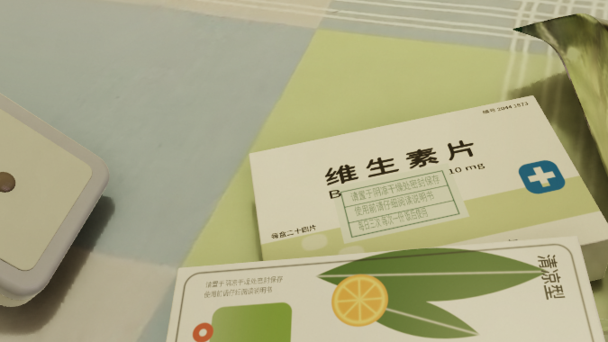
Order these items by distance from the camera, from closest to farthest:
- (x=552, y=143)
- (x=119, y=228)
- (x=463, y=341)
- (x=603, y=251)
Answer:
(x=463, y=341)
(x=603, y=251)
(x=552, y=143)
(x=119, y=228)

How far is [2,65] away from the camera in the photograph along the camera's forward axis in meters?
0.367

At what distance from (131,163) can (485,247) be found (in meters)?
0.171

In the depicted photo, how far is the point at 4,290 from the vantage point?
24.4 cm

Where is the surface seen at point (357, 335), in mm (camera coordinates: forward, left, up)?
(183, -14, -42)

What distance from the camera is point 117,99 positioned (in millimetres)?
337

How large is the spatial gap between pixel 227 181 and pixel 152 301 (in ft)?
0.192

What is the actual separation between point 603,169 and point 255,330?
6.30 inches

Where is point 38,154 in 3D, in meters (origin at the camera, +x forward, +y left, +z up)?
(0.266, 0.097, 0.006)

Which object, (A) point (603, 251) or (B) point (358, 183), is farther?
(B) point (358, 183)

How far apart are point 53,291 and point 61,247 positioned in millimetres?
21

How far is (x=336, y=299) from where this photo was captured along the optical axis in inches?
7.48

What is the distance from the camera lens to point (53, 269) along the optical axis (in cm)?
25.4

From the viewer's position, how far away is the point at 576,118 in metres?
0.291

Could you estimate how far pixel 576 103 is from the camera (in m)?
0.297

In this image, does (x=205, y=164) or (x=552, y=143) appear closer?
(x=552, y=143)

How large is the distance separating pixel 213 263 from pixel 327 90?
100mm

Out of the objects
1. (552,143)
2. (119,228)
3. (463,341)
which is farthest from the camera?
(119,228)

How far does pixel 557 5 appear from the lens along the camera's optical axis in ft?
1.120

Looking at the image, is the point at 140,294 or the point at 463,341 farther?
the point at 140,294

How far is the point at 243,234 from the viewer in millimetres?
275

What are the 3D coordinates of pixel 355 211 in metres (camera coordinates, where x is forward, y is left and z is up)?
(0.244, -0.018, -0.014)

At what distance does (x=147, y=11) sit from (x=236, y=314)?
236mm
